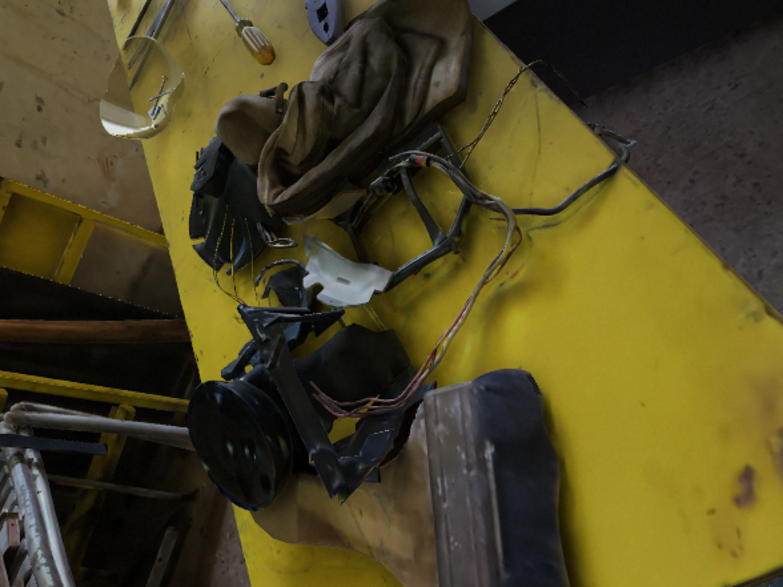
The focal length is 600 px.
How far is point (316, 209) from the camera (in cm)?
41.6
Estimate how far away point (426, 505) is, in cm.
29.8
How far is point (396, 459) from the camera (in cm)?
31.3
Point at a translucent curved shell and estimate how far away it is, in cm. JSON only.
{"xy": [127, 87], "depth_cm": 67.2}
